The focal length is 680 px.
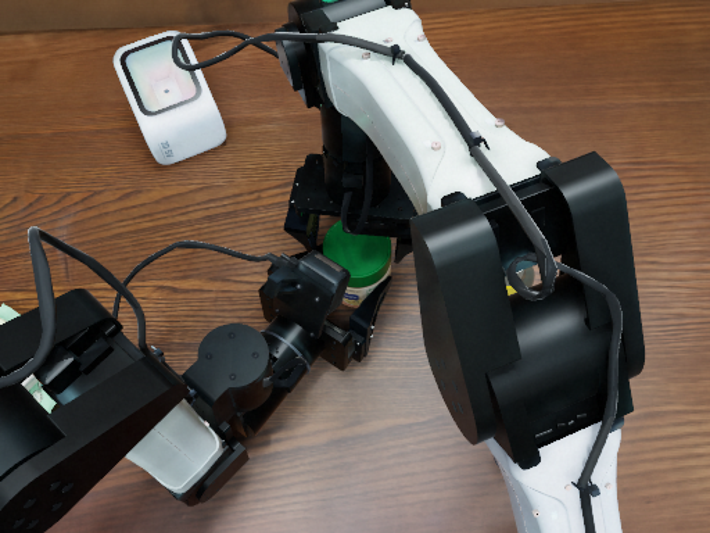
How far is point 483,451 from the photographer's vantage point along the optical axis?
654 mm

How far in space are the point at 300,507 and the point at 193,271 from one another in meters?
0.276

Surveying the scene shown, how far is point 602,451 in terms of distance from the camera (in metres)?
0.344

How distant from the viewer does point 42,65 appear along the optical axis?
0.879 meters

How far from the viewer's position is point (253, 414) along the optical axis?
0.596 m

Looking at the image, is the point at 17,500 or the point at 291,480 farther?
the point at 291,480

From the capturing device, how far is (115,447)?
1.209ft

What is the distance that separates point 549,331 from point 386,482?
1.233 feet

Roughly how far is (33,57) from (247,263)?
0.425 meters

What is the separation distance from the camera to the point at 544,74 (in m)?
0.848

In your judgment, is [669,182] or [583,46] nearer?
[669,182]

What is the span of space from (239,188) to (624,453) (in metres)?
0.497

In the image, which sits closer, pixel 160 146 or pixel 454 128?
pixel 454 128

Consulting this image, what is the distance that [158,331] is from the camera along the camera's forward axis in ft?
2.352

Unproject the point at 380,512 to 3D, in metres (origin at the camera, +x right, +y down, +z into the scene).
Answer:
(0.024, 0.229, 0.633)

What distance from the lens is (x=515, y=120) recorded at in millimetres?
819

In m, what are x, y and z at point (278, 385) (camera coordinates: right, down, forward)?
(-0.068, 0.105, 0.600)

